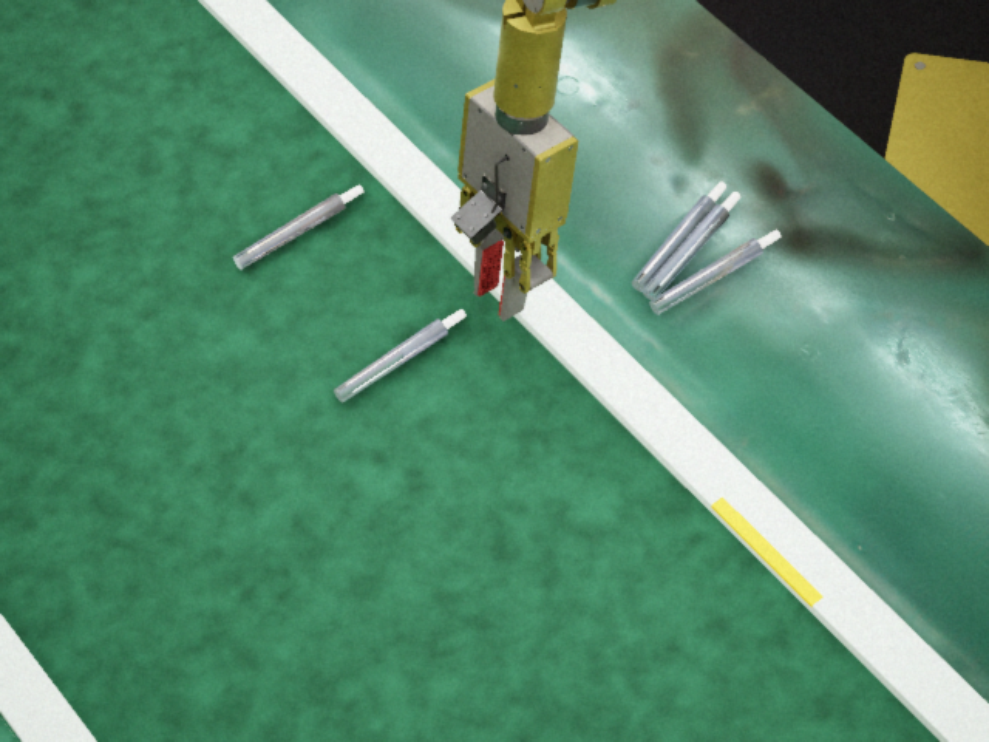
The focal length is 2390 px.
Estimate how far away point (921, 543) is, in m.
1.898
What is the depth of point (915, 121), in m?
2.743
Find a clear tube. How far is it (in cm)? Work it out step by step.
Pixel: (710, 277)
Edge pixels: (652, 310), (780, 232)
Size in the image = √((780 - 652)² + (310 - 232)²) = 150 px
Real size ≈ 13.6 cm
Depth = focal length × real size / size in the image = 2390 × 13.6 / 150 = 216.7 cm
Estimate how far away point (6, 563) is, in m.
1.953
